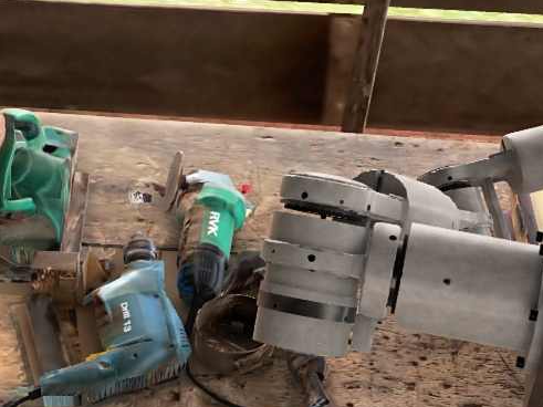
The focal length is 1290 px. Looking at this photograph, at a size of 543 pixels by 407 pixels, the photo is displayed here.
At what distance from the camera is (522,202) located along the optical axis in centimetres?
180.1

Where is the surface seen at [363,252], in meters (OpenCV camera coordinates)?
(0.080, 0.043, 1.121)

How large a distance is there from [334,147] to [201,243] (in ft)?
1.261

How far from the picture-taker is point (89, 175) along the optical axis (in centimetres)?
197.8

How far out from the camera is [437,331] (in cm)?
110.7

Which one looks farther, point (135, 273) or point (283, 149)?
point (283, 149)

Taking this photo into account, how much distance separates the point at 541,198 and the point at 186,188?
50.8cm

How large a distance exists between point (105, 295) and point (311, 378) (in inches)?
11.96

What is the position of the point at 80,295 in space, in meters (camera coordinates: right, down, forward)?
(-0.263, 0.127, 1.784)

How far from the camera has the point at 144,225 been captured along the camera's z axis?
6.308 feet

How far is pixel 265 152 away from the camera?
2072mm

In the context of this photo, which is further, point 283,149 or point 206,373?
point 283,149

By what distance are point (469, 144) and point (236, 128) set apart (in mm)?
384

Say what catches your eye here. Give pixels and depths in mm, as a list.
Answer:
- blue electric drill (132,326): 1694 mm
- green angle grinder (200,259): 1782 mm

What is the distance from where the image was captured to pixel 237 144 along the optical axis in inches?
82.00

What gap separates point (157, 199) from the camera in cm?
196.8

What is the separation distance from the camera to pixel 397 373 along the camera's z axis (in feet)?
5.674

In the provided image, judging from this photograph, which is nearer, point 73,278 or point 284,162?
point 73,278
